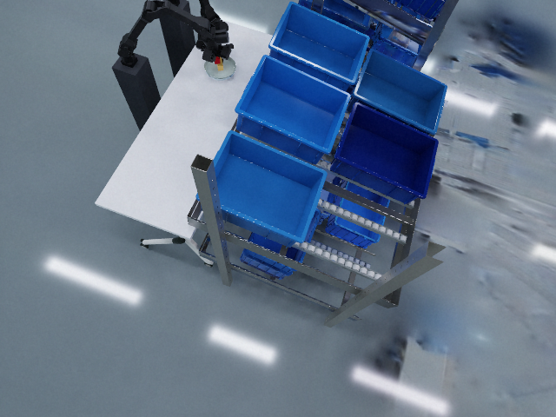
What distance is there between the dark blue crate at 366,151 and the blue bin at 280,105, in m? approximately 0.51 m
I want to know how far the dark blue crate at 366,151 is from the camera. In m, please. approximately 1.95 m
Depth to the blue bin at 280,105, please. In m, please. approximately 1.94 m
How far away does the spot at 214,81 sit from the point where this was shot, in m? approximately 2.14 m
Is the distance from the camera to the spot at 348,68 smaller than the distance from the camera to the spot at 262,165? no
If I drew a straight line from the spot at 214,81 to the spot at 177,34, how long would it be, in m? approximately 0.47 m
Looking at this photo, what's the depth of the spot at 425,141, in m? approximately 1.92 m
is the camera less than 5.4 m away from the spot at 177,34 yes
